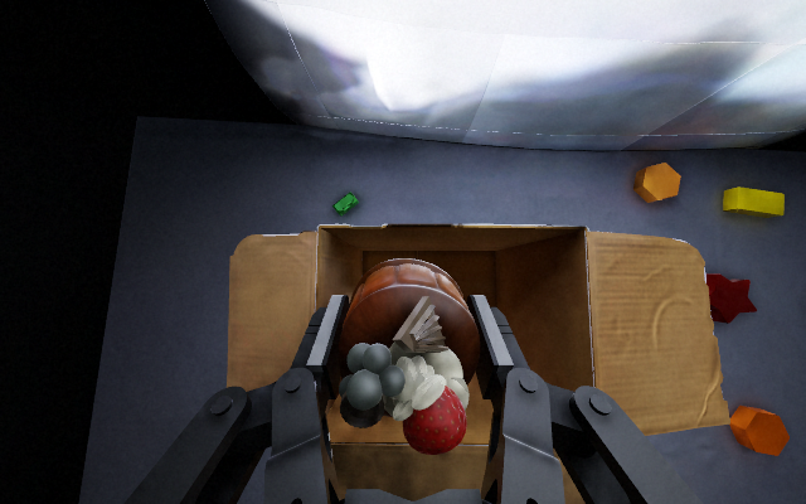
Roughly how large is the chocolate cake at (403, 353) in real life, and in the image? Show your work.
True size ≈ 5.2 cm
Opposite edges: (338, 341), (477, 367)
Apparent size = sqrt((477 - 338)^2 + (367 - 341)^2) = 141 px
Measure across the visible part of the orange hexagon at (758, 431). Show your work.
True size ≈ 4.9 cm
Opposite edges: (750, 448), (768, 412)
Apparent size = sqrt((768 - 750)^2 + (448 - 412)^2) = 40 px
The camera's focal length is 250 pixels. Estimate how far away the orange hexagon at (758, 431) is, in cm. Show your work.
Depth = focal length * true size / apparent size = 250 * 4.9 / 40 = 30.6 cm
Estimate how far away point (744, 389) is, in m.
0.313
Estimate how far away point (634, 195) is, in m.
0.336
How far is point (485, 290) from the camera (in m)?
0.321
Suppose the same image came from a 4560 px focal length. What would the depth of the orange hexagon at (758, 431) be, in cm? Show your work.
Depth = focal length * true size / apparent size = 4560 * 4.9 / 40 = 558.6 cm
